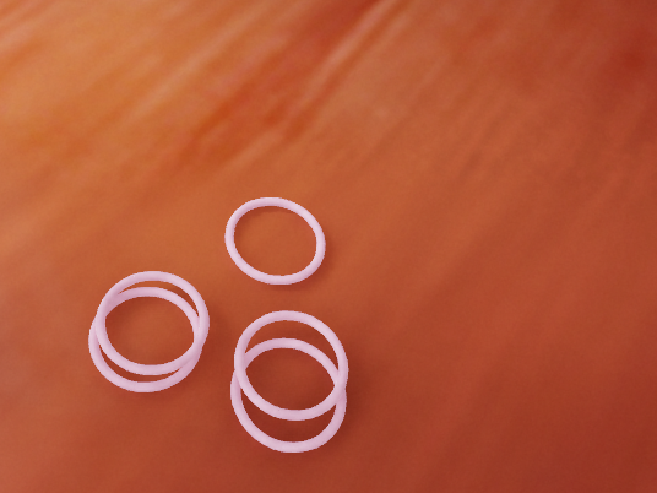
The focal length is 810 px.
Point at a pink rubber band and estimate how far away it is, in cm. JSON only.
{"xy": [246, 388], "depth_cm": 13.5}
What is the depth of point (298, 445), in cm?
13.2
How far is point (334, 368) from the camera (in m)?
0.141
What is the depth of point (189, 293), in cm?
14.7
